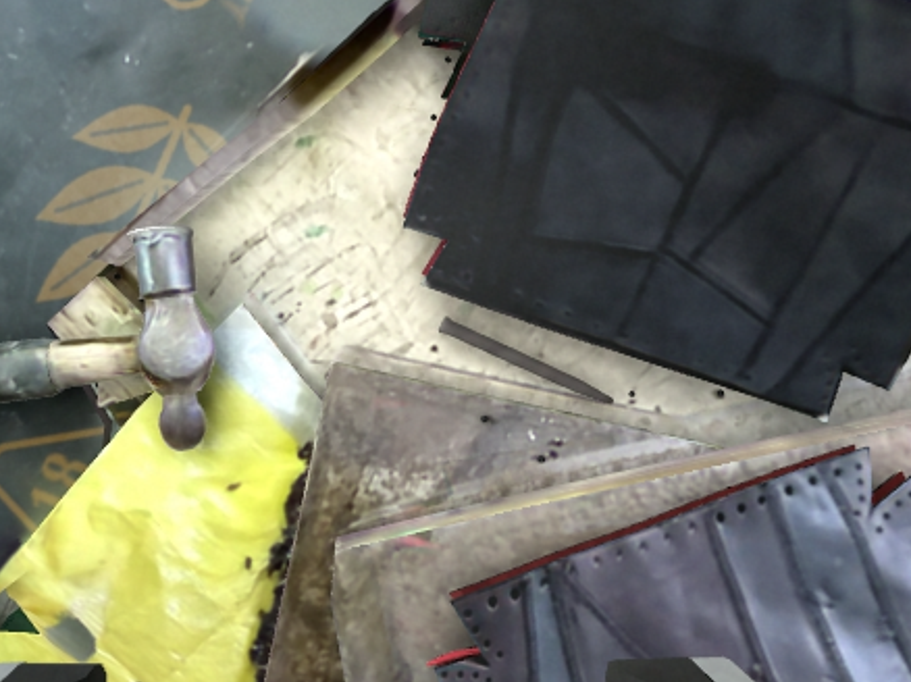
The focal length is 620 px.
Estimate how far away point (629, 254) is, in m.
0.26
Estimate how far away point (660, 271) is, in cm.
25.8
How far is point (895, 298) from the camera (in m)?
0.25
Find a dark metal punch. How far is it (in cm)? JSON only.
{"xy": [593, 394], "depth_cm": 29.5}
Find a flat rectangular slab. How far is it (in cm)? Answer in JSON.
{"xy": [408, 427], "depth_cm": 28.2}
